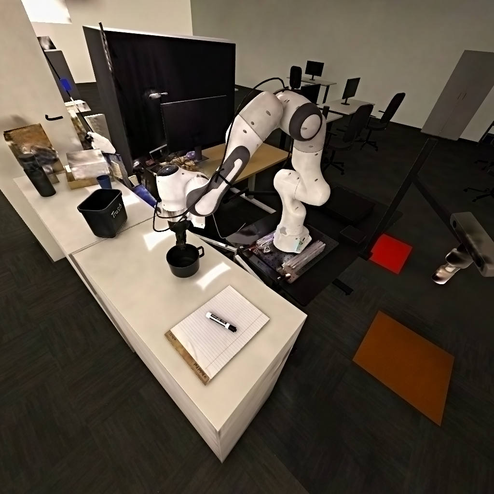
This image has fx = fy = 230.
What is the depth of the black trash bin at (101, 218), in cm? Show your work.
Physical span ≈ 21.1 cm
Edges: (93, 191), (119, 230)
Span in the image = √((119 - 93)² + (230 - 191)²) = 47 px
Distance from the camera = focal length · physical span / span in the image = 230 · 21.1 / 47 = 103.3 cm
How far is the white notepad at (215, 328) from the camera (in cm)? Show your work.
Physical span ≈ 29.4 cm
Edges: (184, 360), (245, 298)
Span in the image = √((245 - 184)² + (360 - 298)²) = 87 px
Distance from the camera = focal length · physical span / span in the image = 230 · 29.4 / 87 = 77.7 cm
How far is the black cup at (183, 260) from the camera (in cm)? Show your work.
Physical span ≈ 14.2 cm
Edges: (181, 277), (187, 243)
Span in the image = √((187 - 181)² + (277 - 243)²) = 35 px
Distance from the camera = focal length · physical span / span in the image = 230 · 14.2 / 35 = 93.3 cm
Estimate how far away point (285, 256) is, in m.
1.253
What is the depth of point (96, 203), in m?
1.096
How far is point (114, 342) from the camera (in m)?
1.773
